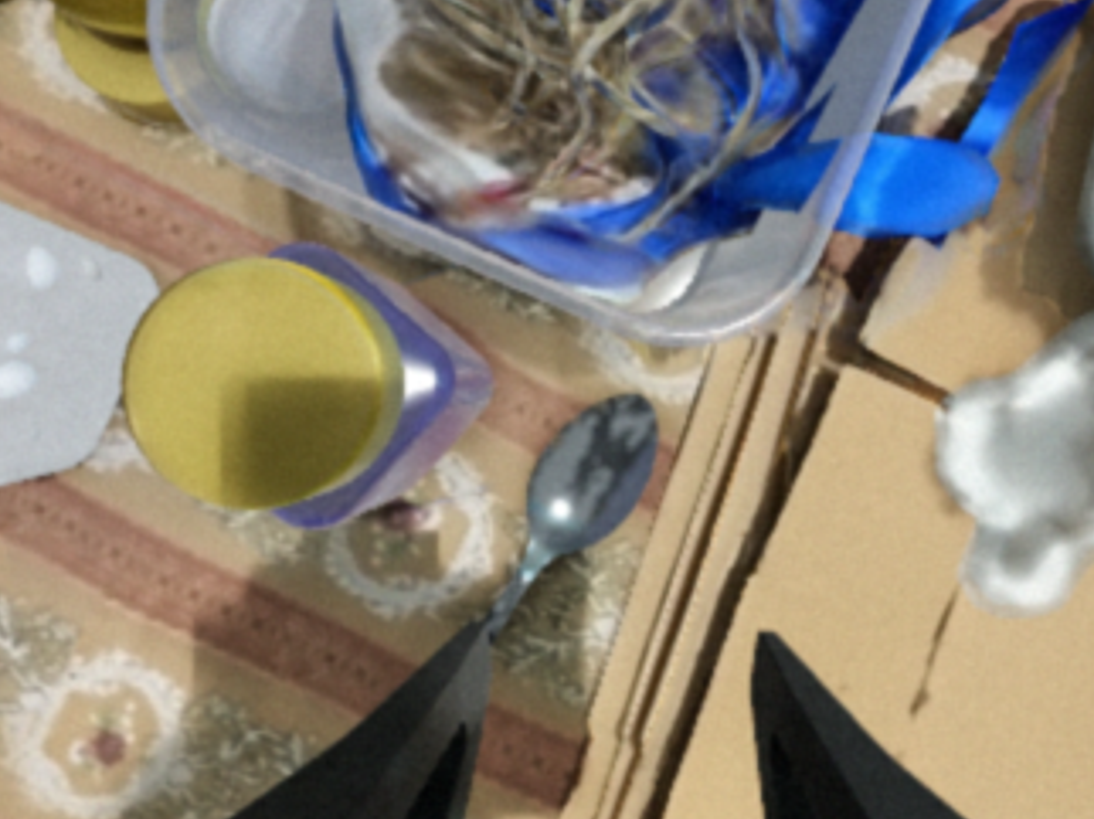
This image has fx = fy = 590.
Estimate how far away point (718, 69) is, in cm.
16.8
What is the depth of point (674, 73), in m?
0.159
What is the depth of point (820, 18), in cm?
16.5
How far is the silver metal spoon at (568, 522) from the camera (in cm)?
21.2
